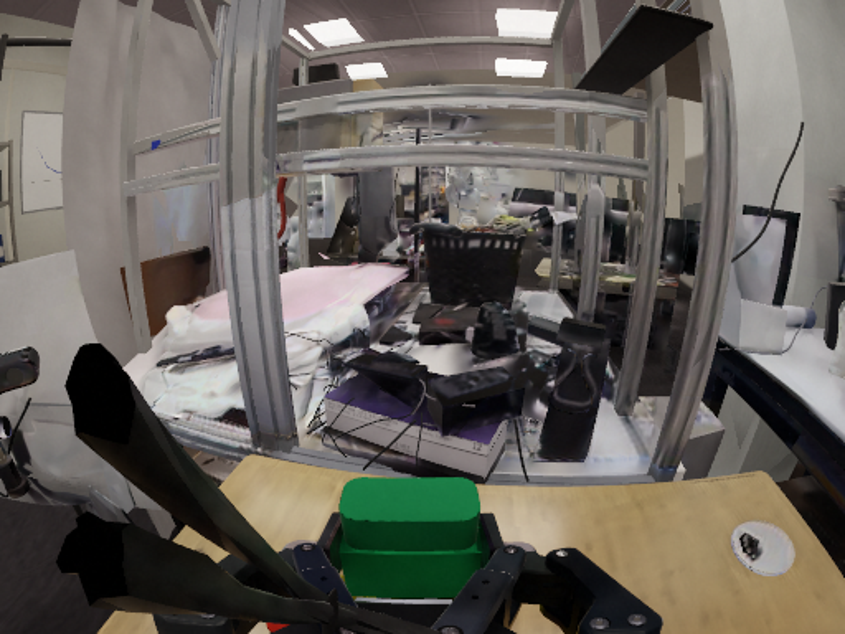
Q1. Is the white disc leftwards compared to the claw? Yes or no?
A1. No

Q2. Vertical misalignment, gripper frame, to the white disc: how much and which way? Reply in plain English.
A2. Estimate: 14.5 cm down.

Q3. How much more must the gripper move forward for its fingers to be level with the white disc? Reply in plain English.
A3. 10.6 cm along the approach axis.

